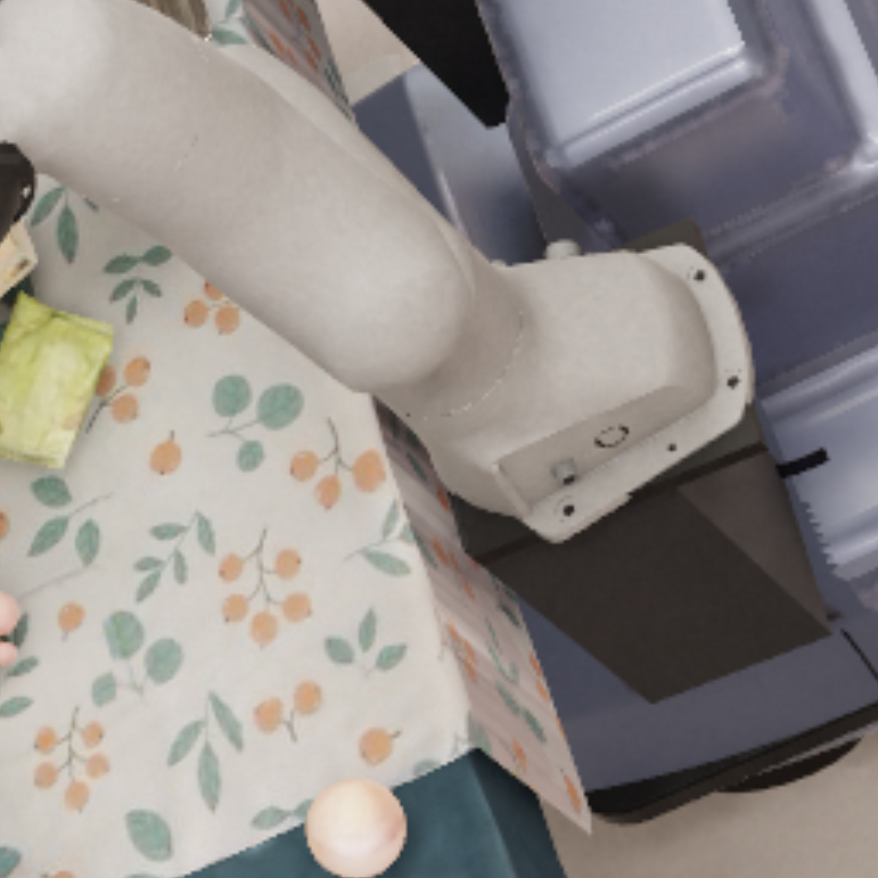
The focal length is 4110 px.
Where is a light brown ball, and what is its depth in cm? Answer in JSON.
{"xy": [346, 821], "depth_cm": 257.4}
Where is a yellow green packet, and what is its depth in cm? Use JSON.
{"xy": [22, 411], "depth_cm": 288.7}
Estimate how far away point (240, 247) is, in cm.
231.7
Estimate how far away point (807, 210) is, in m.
2.816
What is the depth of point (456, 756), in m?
2.621
